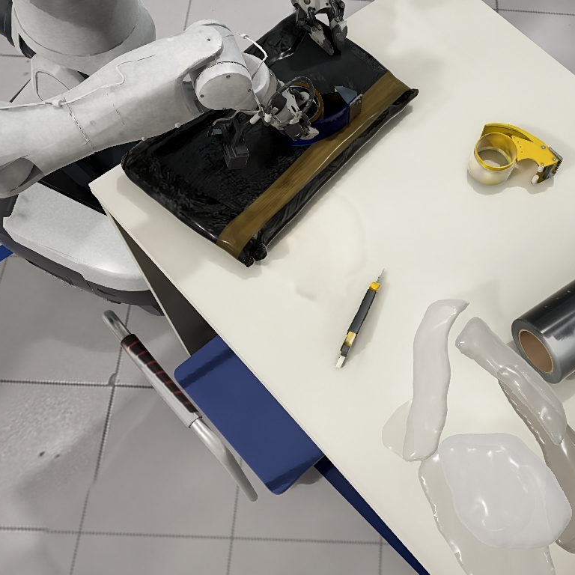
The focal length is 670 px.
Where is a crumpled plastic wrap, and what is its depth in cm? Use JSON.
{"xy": [508, 504], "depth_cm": 91.1}
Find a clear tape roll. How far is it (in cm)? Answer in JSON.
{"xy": [489, 177], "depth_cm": 119.2}
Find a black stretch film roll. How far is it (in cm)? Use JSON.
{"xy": [550, 323], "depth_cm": 100.2}
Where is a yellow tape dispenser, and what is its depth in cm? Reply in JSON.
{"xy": [540, 153], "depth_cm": 118.6}
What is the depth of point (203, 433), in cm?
114.2
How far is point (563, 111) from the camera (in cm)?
129.7
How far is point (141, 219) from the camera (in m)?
1.133
